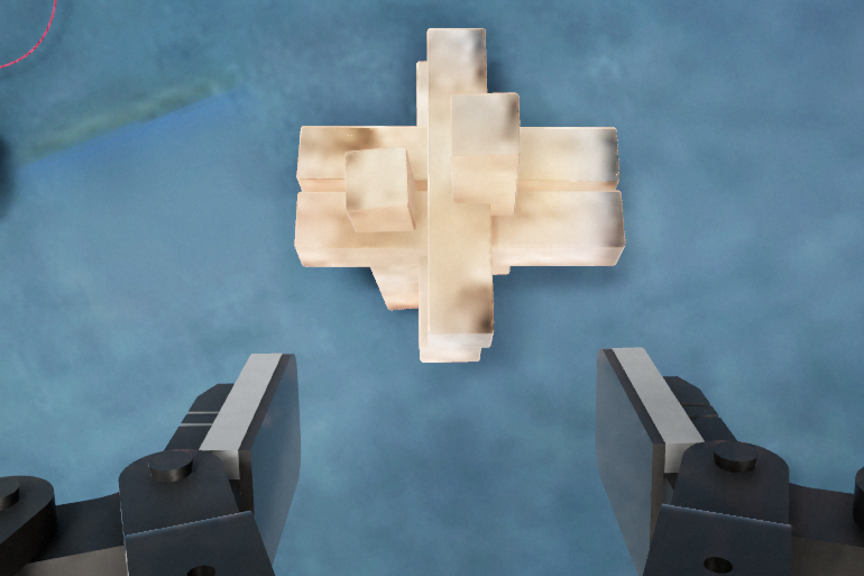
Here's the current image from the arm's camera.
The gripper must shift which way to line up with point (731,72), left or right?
Right.
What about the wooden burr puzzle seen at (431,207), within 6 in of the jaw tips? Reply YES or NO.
YES.
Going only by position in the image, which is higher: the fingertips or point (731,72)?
Point (731,72).
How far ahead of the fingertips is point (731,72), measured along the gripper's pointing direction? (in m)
Approximately 0.104 m.
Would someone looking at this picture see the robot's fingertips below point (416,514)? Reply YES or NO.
NO.
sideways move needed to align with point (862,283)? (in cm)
11.4 cm right.
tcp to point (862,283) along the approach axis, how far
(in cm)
Approximately 10.4 cm.
